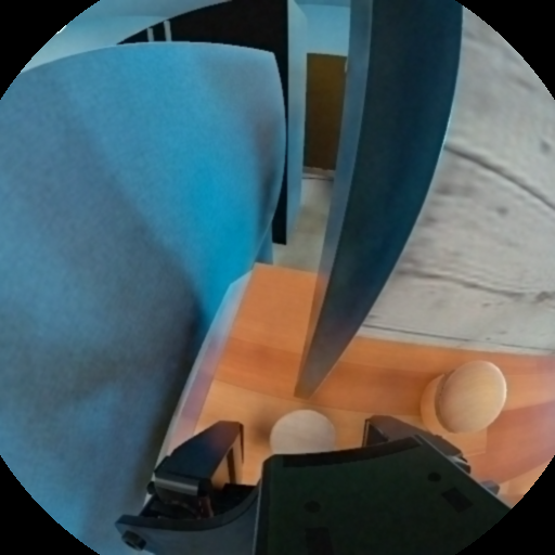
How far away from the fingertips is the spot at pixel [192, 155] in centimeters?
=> ~21.7 centimetres.
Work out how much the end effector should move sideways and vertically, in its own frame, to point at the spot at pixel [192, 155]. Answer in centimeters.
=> 8.7 centimetres left; 18.9 centimetres up.
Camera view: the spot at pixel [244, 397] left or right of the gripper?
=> Left.
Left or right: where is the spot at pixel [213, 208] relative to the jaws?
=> Left.
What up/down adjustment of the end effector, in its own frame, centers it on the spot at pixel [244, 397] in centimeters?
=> 0.7 centimetres up.
